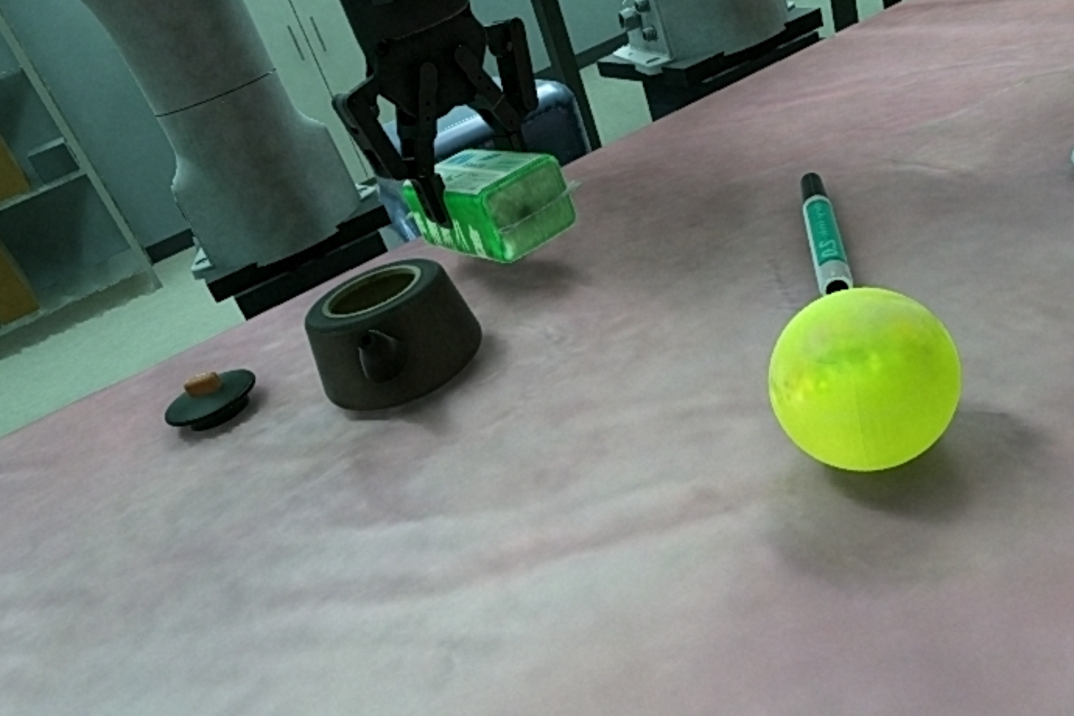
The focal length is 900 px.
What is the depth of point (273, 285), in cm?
79.8
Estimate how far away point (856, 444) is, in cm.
31.0
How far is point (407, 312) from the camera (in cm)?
48.8
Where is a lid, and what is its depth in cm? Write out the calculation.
Location: (217, 405)
Opposite edges: (165, 415), (253, 385)
Size in pixels = √((253 - 165)² + (415 - 385)²) = 93 px
True size ≈ 5.9 cm
Depth = focal length · true size / size in pixels = 900 · 5.9 / 93 = 57.1 cm
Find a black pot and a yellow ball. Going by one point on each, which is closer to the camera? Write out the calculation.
Black pot: at (375, 357), depth ≈ 46.8 cm
Yellow ball: at (872, 413), depth ≈ 30.2 cm
Comparison: 30.2 < 46.8
Closer: yellow ball
